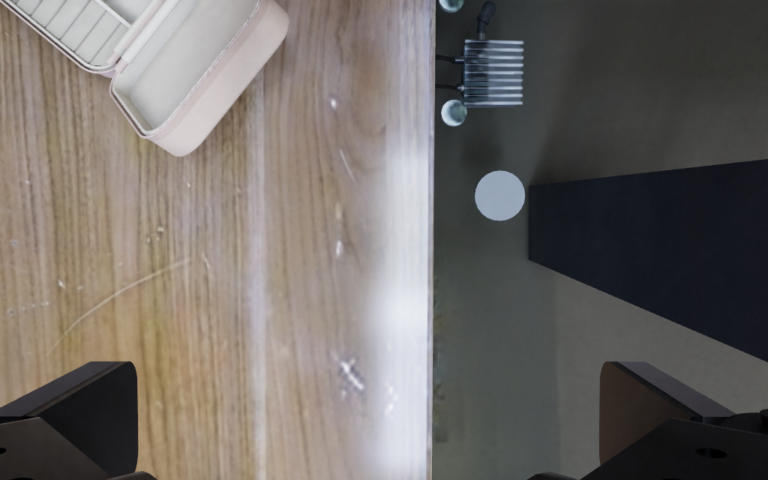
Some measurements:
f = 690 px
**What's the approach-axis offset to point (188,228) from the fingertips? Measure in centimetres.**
31.1 centimetres or so.

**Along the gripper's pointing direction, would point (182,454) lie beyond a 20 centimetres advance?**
Yes

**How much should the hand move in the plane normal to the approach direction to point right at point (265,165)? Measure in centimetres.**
Aligning the claw with point (265,165) in the gripper's own frame takes 7.3 centimetres left and 6.7 centimetres up.

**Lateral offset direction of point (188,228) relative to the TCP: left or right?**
Pretty sure it's left.

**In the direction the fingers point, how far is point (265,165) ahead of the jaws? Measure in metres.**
0.310 metres ahead.

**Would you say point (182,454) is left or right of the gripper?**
Going by the photo, left.

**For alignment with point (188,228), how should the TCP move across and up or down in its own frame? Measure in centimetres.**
It's 12.3 centimetres left and 2.7 centimetres up in the gripper's frame.

